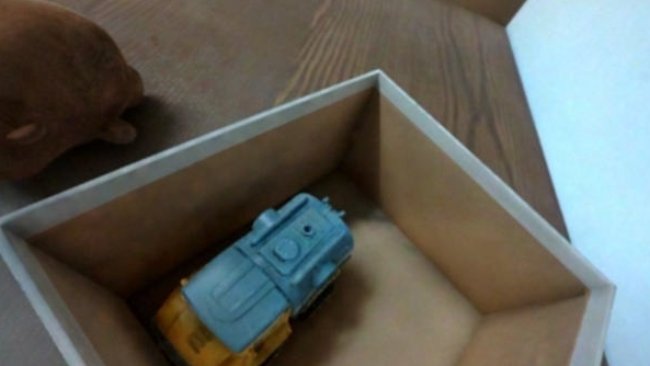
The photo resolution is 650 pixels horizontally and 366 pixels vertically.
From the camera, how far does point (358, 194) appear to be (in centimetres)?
24.9

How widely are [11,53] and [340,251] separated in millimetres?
186

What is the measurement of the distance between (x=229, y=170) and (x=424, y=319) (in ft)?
0.563

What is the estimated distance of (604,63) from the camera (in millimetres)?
317

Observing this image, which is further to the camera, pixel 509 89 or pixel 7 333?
pixel 509 89

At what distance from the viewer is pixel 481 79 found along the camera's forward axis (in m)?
0.426

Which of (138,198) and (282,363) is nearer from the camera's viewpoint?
(138,198)

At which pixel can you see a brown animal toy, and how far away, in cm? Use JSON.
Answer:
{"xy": [10, 93], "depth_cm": 15.9}

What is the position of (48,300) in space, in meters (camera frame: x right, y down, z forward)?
(-0.074, 0.033, 0.084)

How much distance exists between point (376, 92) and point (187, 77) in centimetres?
18.5

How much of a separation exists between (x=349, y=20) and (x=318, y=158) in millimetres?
293

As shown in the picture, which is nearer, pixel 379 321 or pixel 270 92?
pixel 379 321

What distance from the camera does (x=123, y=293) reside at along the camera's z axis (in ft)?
0.542

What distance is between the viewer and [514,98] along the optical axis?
42.3 centimetres

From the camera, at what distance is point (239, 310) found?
0.390ft

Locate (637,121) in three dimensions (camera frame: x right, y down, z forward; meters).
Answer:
(0.319, -0.063, 0.257)

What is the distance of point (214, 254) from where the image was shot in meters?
0.195

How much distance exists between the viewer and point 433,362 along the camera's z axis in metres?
0.183
